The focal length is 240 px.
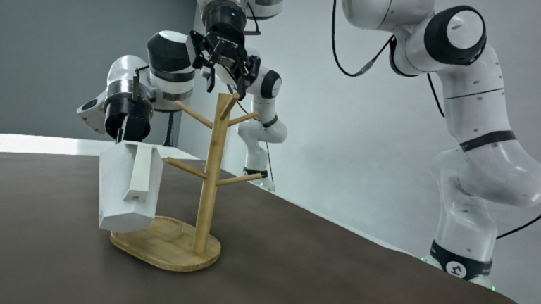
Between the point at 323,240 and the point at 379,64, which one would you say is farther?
the point at 379,64

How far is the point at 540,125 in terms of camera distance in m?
0.840

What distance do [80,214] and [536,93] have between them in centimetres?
141.3

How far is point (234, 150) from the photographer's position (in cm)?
222.7

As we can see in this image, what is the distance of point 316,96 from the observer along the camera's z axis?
5.136 feet

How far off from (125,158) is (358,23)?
53.2 cm

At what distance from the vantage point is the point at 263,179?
3.922ft

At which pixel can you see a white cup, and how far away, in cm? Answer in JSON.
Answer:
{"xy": [118, 209], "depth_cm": 29.5}

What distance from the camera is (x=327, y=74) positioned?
1515mm

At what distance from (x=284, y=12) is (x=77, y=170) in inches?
66.43

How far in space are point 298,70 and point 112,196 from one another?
1577 millimetres

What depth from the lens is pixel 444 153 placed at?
2.170ft

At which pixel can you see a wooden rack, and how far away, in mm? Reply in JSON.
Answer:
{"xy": [188, 245], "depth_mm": 448}

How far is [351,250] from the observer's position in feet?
1.887

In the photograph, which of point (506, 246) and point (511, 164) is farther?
point (506, 246)

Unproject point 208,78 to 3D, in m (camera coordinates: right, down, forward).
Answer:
(-0.102, -0.122, 0.405)

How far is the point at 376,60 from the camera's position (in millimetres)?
1286

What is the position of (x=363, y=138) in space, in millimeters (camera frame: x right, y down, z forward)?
(501, -74, 1312)

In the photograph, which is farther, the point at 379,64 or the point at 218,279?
the point at 379,64
